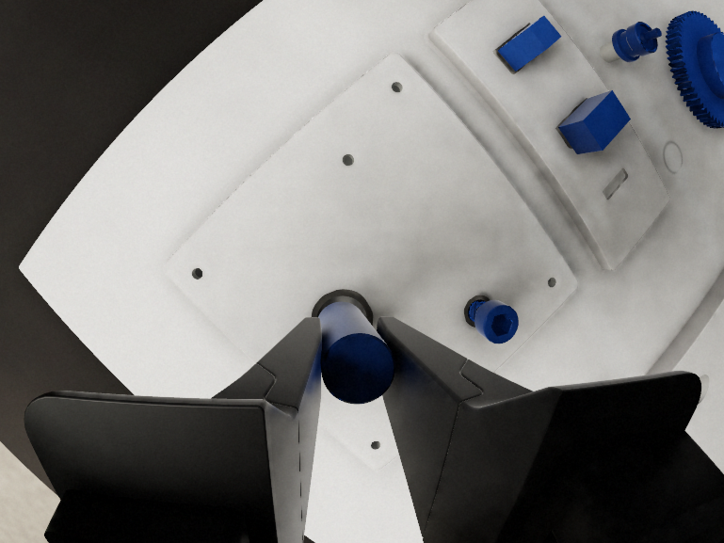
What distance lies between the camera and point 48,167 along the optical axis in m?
0.131

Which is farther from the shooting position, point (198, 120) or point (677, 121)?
point (677, 121)

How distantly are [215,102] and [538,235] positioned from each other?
4.88 inches

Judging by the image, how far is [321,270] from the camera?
0.137 meters

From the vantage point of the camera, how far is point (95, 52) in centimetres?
12.7

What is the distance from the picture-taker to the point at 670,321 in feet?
0.563

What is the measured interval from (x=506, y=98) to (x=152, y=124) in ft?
0.412

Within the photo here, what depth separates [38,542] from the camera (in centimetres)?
101.5

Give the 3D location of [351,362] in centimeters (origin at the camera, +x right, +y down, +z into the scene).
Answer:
(-0.2, 1.9, 8.8)

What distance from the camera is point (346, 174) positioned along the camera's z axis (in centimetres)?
13.4

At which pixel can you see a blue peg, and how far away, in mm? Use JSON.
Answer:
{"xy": [370, 361], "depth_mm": 88}

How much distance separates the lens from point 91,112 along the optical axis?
13.1 cm

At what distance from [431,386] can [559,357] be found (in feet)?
0.384

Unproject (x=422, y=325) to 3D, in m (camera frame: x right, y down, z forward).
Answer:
(0.021, 0.018, 0.144)

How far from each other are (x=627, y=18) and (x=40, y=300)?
11.43 inches

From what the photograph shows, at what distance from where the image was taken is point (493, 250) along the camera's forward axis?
0.472 feet

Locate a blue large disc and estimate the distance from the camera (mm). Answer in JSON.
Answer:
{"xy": [689, 56], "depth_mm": 144}

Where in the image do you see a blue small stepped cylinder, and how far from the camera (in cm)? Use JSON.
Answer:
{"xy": [637, 38], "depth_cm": 12.2}

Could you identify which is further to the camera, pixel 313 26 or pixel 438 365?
pixel 313 26

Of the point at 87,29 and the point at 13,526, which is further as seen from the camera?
the point at 13,526

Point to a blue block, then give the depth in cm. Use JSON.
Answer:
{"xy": [541, 28], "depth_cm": 11.8}

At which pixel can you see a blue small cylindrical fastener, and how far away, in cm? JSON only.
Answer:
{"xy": [501, 323], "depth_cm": 13.3}
